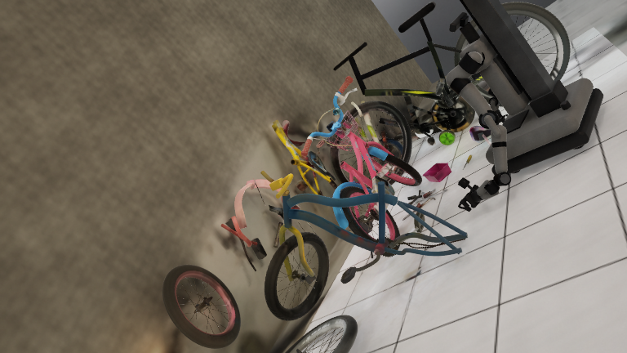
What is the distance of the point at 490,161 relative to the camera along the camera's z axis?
263.4cm

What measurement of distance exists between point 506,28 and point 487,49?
0.477 ft

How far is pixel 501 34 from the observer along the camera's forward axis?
2448 millimetres

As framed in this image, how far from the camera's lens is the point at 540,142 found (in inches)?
96.02

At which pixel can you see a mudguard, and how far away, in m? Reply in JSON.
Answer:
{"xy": [239, 212], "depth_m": 2.968}

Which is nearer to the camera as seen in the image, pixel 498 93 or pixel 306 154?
pixel 498 93

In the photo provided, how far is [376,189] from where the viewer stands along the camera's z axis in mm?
2980

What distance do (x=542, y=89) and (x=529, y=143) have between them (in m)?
0.27

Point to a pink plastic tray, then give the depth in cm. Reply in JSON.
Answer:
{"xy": [439, 176], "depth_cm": 333.3}

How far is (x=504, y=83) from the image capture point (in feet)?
8.32

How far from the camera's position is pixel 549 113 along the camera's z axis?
2.50m

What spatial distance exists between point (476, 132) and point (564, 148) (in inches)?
41.19

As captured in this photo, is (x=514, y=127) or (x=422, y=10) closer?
(x=514, y=127)

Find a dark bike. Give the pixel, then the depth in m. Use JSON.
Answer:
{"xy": [393, 92], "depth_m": 3.612}

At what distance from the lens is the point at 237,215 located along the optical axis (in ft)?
9.75

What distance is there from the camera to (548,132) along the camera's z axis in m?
2.39

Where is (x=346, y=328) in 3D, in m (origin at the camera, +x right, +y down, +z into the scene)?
(0.143, 0.661, 2.274)

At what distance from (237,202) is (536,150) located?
160.6cm

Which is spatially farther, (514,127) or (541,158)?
(514,127)

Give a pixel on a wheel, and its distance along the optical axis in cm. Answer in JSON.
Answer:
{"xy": [346, 321], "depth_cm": 235.5}

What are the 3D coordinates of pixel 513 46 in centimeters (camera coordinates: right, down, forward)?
(93.3, -60.9, 244.9)
